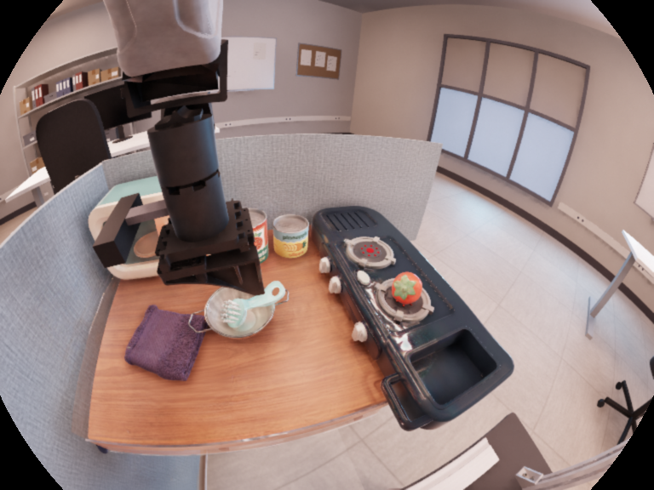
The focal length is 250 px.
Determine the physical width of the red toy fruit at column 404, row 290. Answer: 40mm
